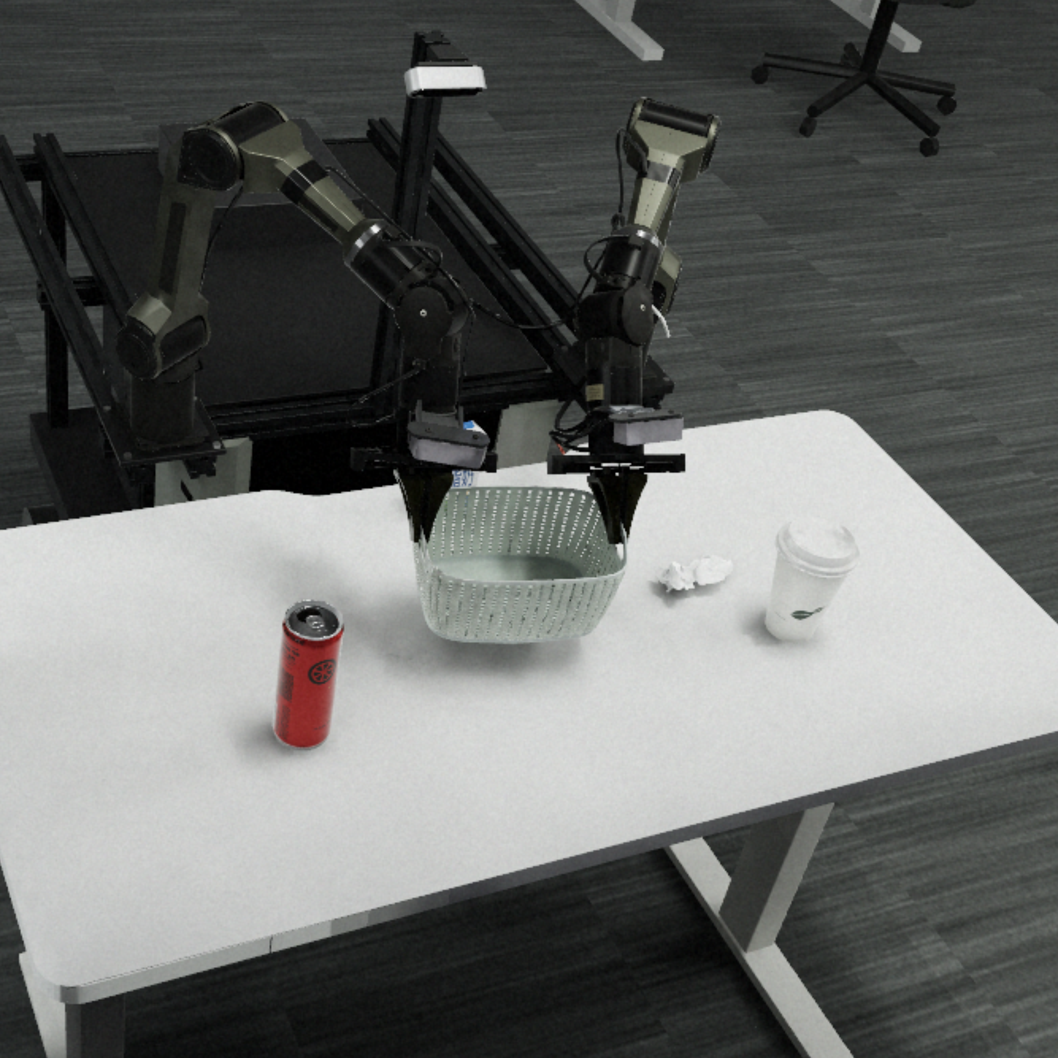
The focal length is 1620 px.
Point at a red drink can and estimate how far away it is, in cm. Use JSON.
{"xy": [303, 700], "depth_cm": 151.8}
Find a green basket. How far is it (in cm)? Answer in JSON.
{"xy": [541, 605], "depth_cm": 161.8}
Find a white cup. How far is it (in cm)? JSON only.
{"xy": [805, 559], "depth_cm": 171.4}
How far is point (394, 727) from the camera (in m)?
1.609
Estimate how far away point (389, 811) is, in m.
1.524
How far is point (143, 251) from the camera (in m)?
2.248
